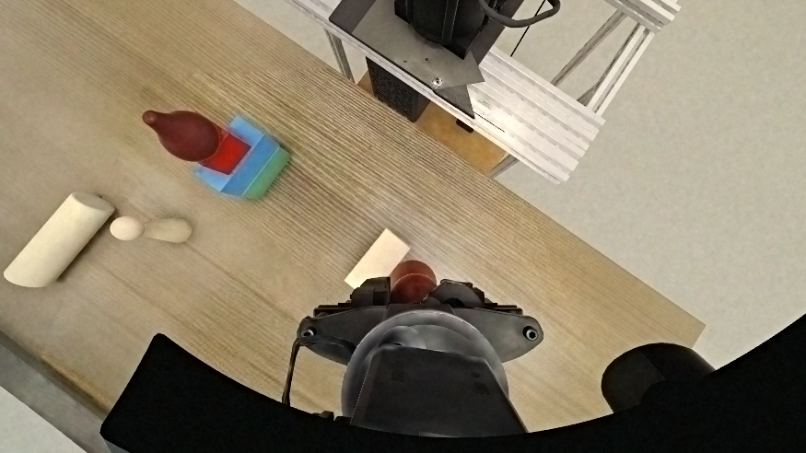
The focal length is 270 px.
From what the wrist cam shows, up or down to be dead-on the green block located at <254, 192>?
up

Which is closer to the hand's fingertips, the red cube or the natural wood cylinder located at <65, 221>?
the red cube

How far left or right of the fingertips is the blue block located at <231, 184> (m)?
0.151 metres left

Looking at this wrist-camera photo, should the end effector go up or down to be pointed right at the blue block located at <231, 184>?
up

Sideways distance, fingertips to the green block located at <254, 192> (m)?
0.152 metres left

Along the gripper's forward direction, how far do the fingertips have left to the green block located at <254, 192> (m)?
0.080 metres

